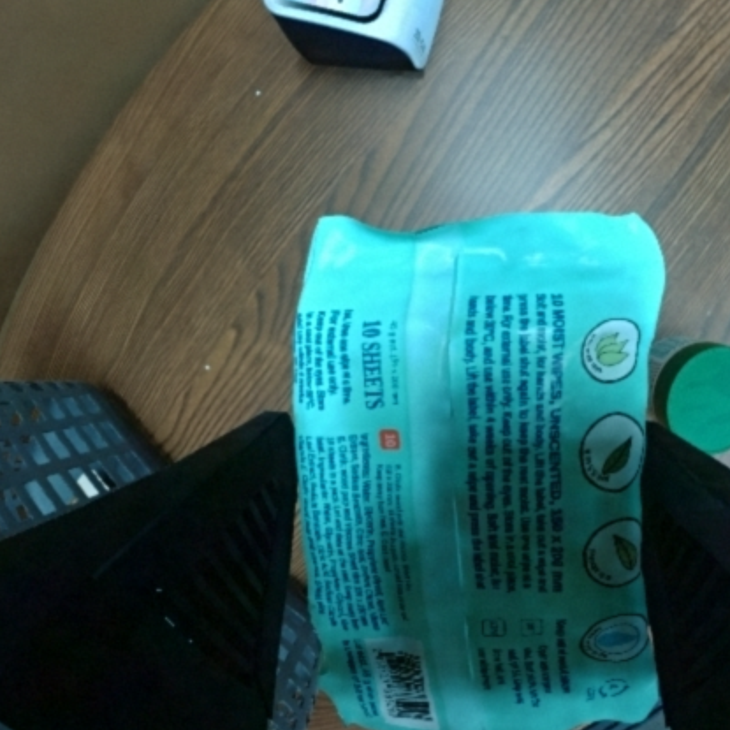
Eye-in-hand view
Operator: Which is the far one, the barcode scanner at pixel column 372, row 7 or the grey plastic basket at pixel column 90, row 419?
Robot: The grey plastic basket.
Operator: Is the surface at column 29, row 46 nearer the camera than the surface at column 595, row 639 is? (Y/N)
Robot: N.
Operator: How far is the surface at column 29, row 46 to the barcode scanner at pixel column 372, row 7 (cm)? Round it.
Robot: 29cm.
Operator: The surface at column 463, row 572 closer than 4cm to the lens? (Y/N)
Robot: N.
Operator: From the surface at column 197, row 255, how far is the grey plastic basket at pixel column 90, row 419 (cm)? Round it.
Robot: 17cm.
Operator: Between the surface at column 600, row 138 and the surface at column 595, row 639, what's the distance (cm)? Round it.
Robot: 33cm.
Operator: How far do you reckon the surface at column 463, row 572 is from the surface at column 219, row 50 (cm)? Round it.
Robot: 46cm.
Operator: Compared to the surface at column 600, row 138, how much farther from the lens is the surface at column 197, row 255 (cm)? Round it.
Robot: 11cm.
